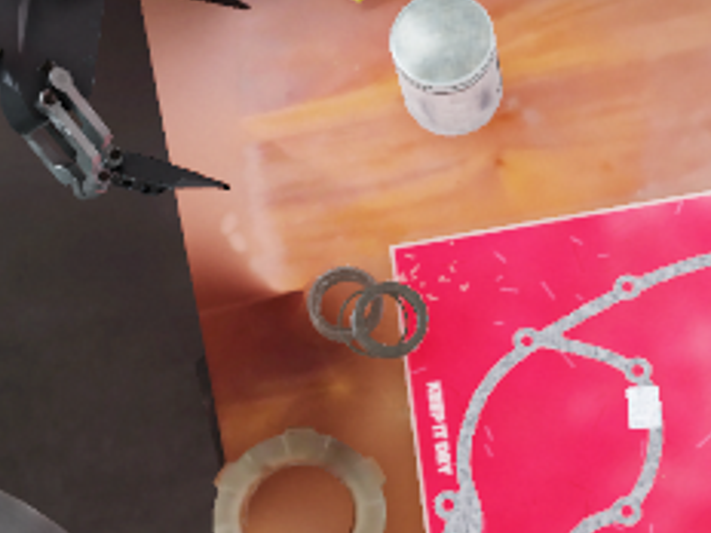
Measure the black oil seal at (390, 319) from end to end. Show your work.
Actual span: about 4.1 cm
Edge pixels: (390, 281), (390, 358)
Span in the image = 358 - 281 = 77 px
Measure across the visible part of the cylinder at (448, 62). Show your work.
Actual span: about 5.5 cm
Edge pixels: (398, 75), (495, 51)
Span in the image = sqrt((495 - 398)^2 + (75 - 51)^2) = 100 px
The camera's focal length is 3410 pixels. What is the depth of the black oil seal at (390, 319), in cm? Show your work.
Depth = focal length * actual span / span in the image = 3410 * 4.1 / 77 = 181.6 cm
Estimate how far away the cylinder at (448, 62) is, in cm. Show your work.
Depth = focal length * actual span / span in the image = 3410 * 5.5 / 100 = 187.6 cm
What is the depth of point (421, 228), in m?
1.87
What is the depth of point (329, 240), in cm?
187.7
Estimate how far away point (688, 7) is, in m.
1.91
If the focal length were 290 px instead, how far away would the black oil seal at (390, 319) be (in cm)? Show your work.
Depth = focal length * actual span / span in the image = 290 * 4.1 / 77 = 15.4 cm
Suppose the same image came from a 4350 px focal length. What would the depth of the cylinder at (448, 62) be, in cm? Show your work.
Depth = focal length * actual span / span in the image = 4350 * 5.5 / 100 = 239.2 cm
